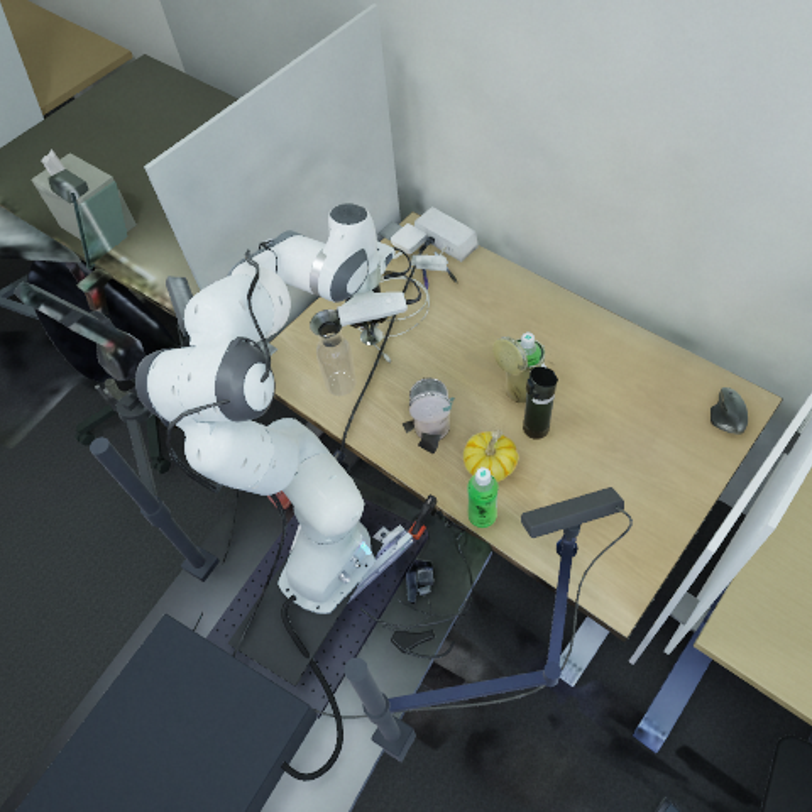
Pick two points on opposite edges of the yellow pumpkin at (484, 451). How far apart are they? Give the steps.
True span ≈ 12.5 cm
Edges: (465, 446), (517, 460)
Span in pixels = √((517 − 465)² + (460 − 446)²) = 54 px
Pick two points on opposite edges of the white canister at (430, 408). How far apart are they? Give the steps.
True span ≈ 13.0 cm
Edges: (429, 432), (433, 378)
Span in pixels = √((433 − 429)² + (432 − 378)²) = 54 px
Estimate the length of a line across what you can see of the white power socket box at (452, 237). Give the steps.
True span ≈ 18.9 cm
Edges: (419, 218), (474, 250)
Span in pixels = √((474 − 419)² + (250 − 218)²) = 64 px
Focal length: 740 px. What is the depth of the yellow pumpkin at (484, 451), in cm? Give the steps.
Depth = focal length × true span / span in pixels = 740 × 12.5 / 54 = 171.3 cm
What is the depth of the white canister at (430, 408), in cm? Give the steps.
Depth = focal length × true span / span in pixels = 740 × 13.0 / 54 = 178.1 cm
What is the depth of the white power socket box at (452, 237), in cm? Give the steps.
Depth = focal length × true span / span in pixels = 740 × 18.9 / 64 = 218.5 cm
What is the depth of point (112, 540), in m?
2.542
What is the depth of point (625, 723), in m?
2.111
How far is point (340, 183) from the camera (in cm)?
197.2
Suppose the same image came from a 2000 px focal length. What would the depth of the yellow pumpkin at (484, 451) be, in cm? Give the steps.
Depth = focal length × true span / span in pixels = 2000 × 12.5 / 54 = 463.0 cm
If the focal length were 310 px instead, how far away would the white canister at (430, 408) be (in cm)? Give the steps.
Depth = focal length × true span / span in pixels = 310 × 13.0 / 54 = 74.6 cm
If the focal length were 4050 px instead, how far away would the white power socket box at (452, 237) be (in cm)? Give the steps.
Depth = focal length × true span / span in pixels = 4050 × 18.9 / 64 = 1196.0 cm
